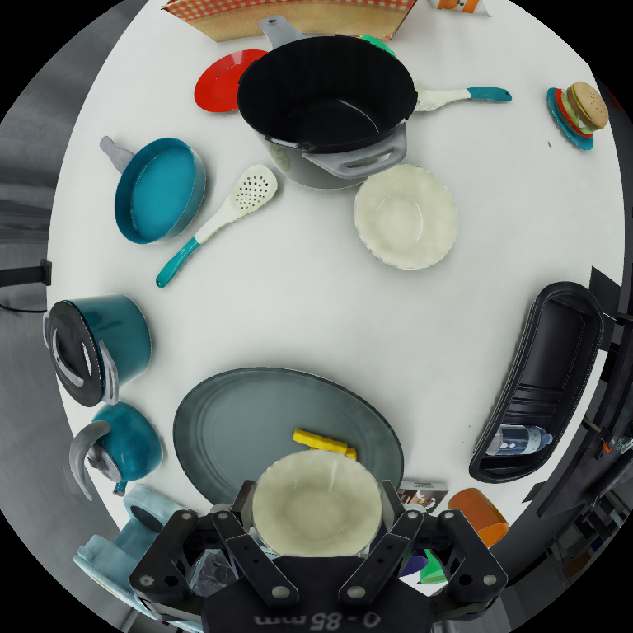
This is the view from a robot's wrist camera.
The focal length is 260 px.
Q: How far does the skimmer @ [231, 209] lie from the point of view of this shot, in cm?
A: Approx. 21 centimeters.
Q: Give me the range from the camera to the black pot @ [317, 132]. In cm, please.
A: Approx. 19 centimeters.
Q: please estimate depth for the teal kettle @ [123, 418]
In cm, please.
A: Approx. 24 centimeters.
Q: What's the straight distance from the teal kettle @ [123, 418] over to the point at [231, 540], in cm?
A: Approx. 28 centimeters.
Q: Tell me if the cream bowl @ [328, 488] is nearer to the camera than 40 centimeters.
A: Yes.
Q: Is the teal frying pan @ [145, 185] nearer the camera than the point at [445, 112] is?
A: No.
